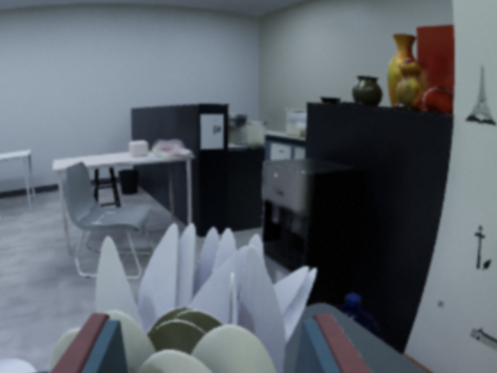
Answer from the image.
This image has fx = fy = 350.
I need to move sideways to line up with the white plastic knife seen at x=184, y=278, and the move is 13 millimeters to the left.
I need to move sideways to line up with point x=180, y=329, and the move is 10 millimeters to the left.
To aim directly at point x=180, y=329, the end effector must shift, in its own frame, down.
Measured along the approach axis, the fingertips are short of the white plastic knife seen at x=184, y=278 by 84 millimeters.
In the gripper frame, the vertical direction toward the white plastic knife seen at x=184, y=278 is down.
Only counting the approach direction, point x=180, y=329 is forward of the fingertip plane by 28 millimeters.
